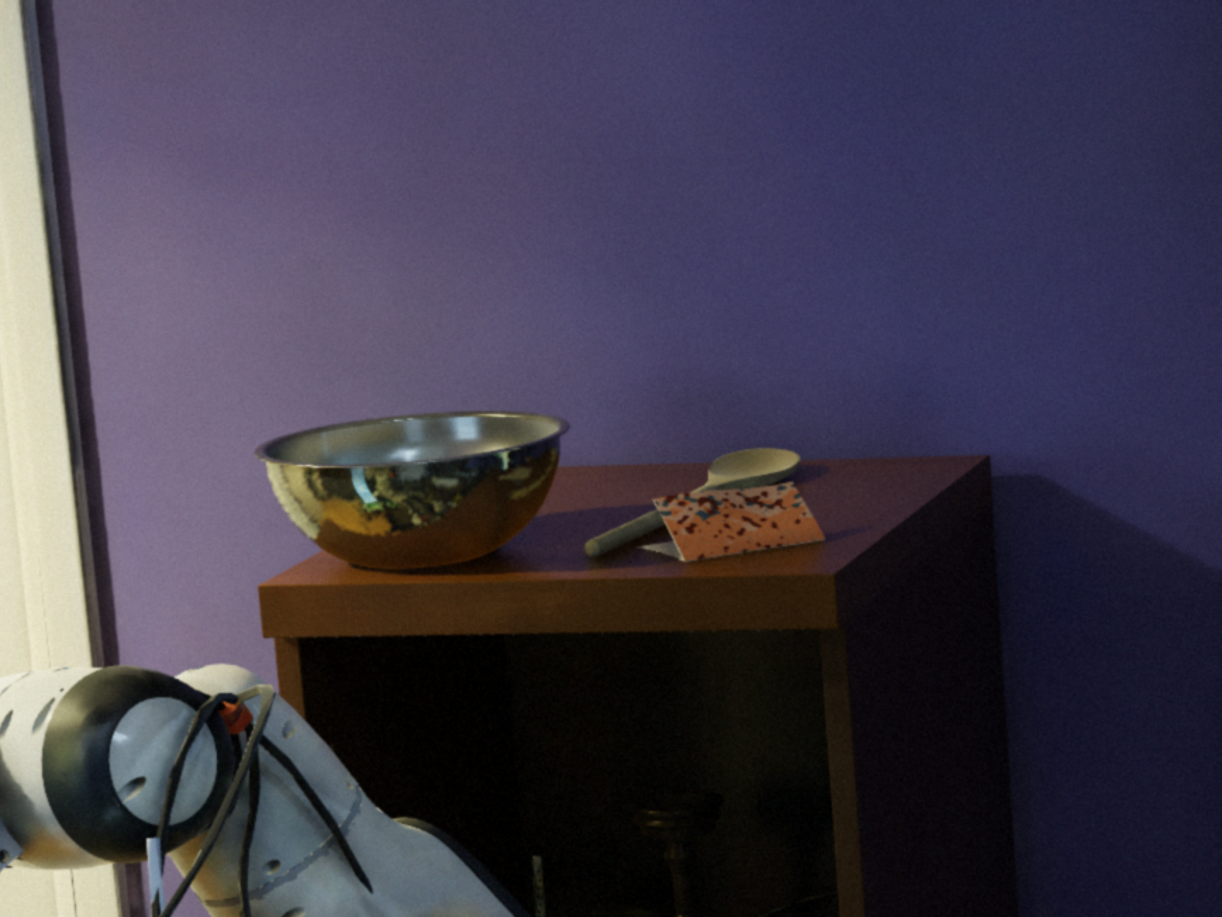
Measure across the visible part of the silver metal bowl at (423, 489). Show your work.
True size ≈ 16.9 cm
Edges: (279, 502), (553, 479)
Size in pixels = √((553 - 279)² + (502 - 479)²) = 275 px
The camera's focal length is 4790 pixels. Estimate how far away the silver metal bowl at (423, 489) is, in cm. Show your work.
Distance from the camera = focal length · true size / size in pixels = 4790 · 16.9 / 275 = 294.4 cm
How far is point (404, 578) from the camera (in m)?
2.93
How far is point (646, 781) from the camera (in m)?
3.31
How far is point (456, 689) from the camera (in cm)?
323.4
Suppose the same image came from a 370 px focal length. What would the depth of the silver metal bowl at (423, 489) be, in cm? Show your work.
Distance from the camera = focal length · true size / size in pixels = 370 · 16.9 / 275 = 22.7 cm
